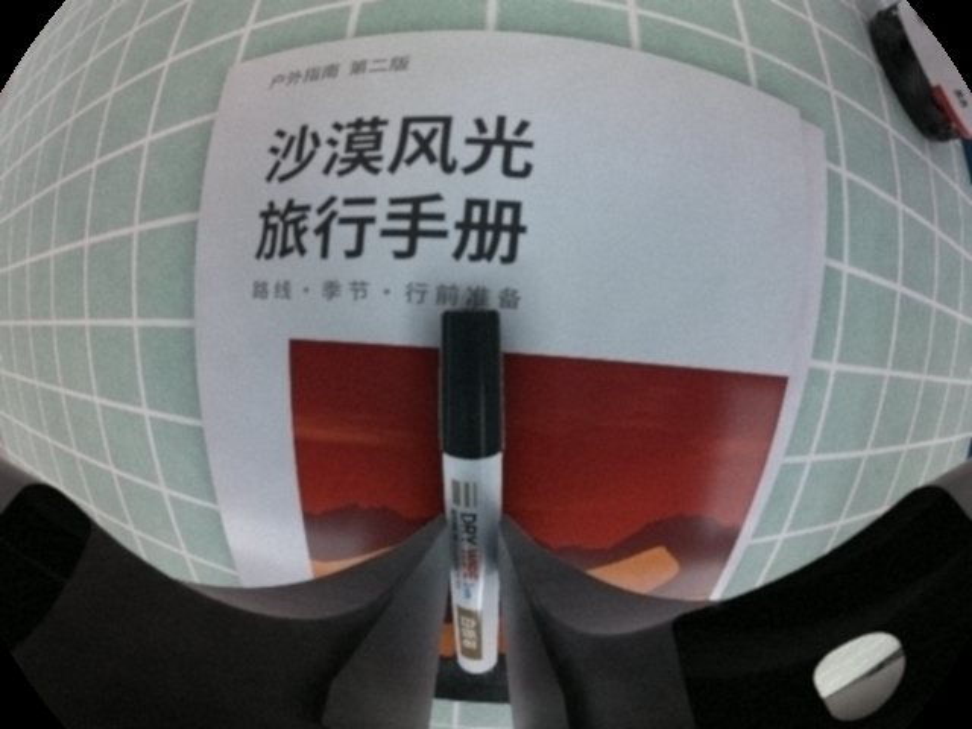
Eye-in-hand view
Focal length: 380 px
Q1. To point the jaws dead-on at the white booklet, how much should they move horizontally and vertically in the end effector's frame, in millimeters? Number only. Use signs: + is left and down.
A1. (-113, -14)

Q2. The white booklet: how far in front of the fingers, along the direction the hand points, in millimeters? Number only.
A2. 7

